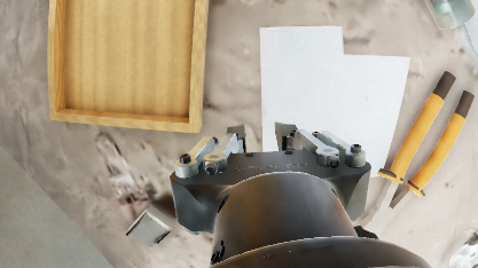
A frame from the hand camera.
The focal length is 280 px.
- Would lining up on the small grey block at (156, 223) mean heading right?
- no
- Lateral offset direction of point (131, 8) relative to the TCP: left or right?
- left
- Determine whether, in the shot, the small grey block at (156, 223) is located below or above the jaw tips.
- below
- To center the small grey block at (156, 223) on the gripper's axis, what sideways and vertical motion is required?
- 103 mm to the left and 110 mm down
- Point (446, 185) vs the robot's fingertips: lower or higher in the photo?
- lower
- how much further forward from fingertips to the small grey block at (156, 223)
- 6 mm
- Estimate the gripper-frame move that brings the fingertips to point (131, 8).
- 113 mm to the left, 103 mm up and 13 mm forward
